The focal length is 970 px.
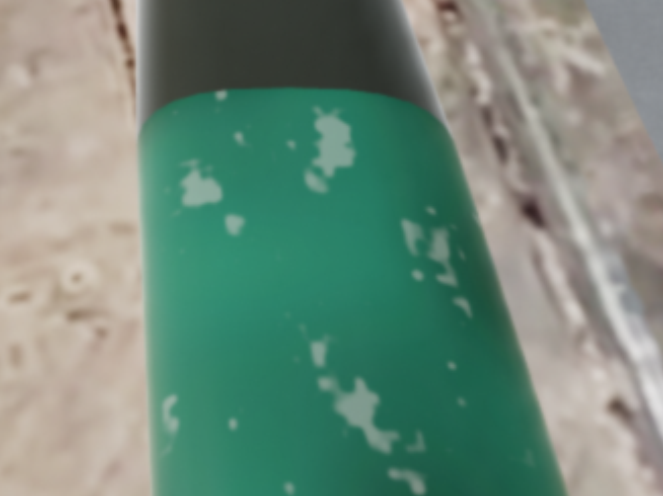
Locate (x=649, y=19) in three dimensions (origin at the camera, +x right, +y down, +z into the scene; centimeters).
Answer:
(22.6, -16.2, 69.6)

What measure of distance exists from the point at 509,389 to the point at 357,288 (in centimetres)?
2.3

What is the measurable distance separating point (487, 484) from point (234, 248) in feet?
0.151

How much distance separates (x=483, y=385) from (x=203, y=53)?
0.226 feet

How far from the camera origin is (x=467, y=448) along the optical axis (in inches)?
4.52

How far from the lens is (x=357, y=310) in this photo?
125 mm

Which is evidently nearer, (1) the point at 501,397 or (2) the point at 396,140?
(1) the point at 501,397

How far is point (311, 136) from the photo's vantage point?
14.1 cm

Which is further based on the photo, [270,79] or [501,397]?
[270,79]

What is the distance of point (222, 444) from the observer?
117 mm

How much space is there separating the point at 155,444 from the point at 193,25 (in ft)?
0.224

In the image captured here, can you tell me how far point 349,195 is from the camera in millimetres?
135

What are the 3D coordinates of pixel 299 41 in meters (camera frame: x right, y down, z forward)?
(-0.005, -0.032, 0.152)

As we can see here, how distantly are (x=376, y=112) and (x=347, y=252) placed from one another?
0.026 meters

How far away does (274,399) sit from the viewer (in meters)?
0.118

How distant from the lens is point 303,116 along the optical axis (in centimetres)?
14.3

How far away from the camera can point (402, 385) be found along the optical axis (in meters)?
0.119

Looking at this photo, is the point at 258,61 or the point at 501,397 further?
the point at 258,61

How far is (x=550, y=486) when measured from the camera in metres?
0.118

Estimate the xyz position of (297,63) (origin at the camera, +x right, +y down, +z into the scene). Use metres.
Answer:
(-0.005, -0.028, 0.149)

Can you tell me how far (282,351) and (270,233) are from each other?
0.059 ft
